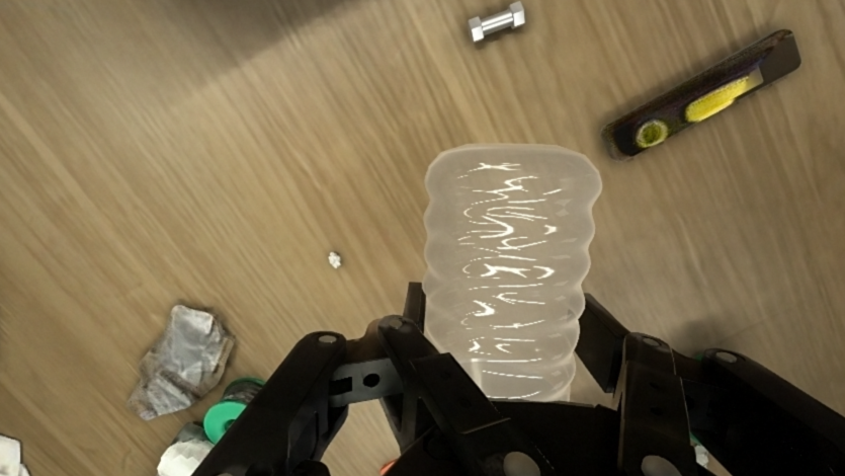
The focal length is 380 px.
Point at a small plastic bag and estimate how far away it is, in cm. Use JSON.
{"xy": [187, 337], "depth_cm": 29.1}
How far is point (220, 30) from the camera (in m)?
0.23
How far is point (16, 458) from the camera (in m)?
0.34
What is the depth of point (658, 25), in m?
0.22
